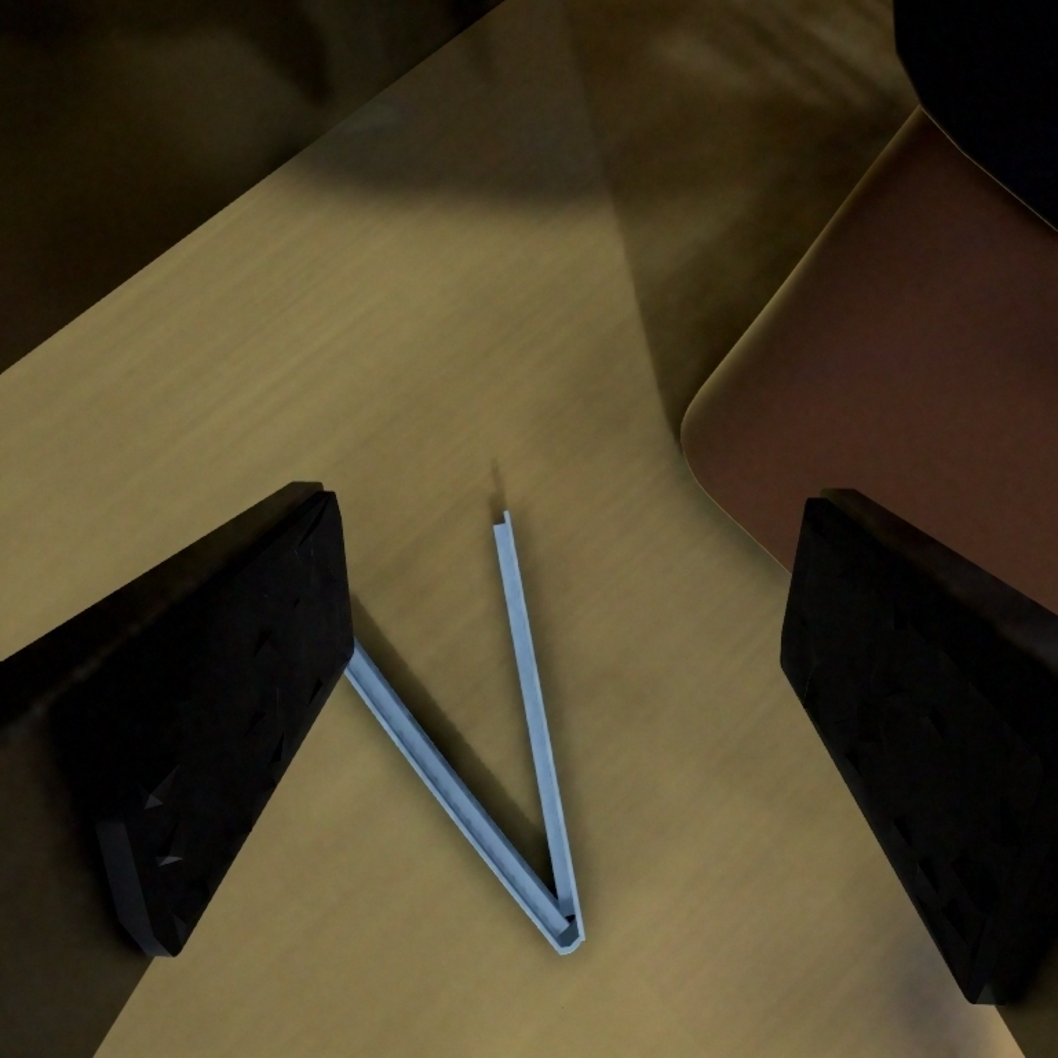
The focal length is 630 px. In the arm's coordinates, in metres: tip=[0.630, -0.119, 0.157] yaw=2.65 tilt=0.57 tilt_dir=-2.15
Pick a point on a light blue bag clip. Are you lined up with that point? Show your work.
Light blue bag clip: pixel (569, 938)
Spot straight below the gripper: (540, 624)
Offset right in the image ≈ 0.012 m
Offset up in the image ≈ -0.096 m
Image right, in the arm's axes = (cos(yaw), sin(yaw)) = (cos(2.65), sin(2.65)) = (-0.882, 0.472)
Image up, in the arm's axes = (-sin(yaw), cos(yaw)) = (-0.472, -0.882)
Move = offset right × image right + offset up × image up = 0.012 × (-0.882, 0.472) + (-0.096) × (-0.472, -0.882) = (0.035, 0.090) m
Target = tip + move = (0.630, -0.119) + (0.035, 0.090) = (0.665, -0.029) m
Length of the move = √(0.035² + 0.090²) = 0.097 m
Lined up (within 0.02 m)? 0.097 ≥ 0.02, so no
